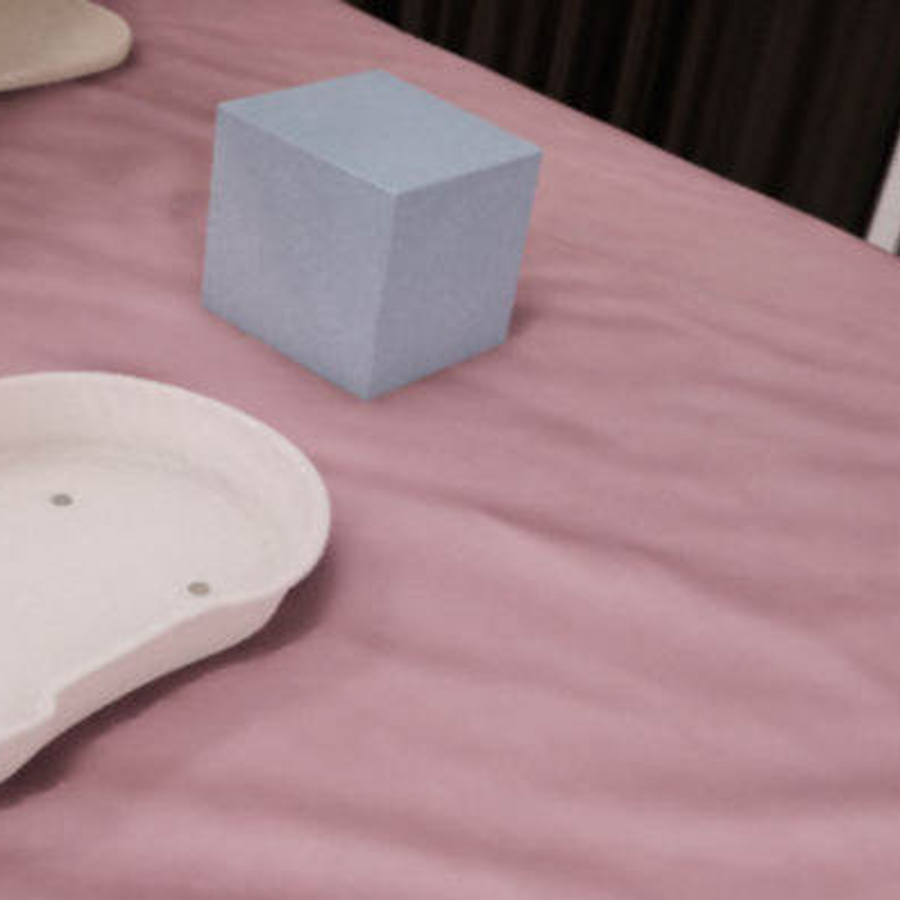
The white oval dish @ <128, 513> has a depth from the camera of 16.5 inches.
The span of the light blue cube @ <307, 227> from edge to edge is 3.9 inches.
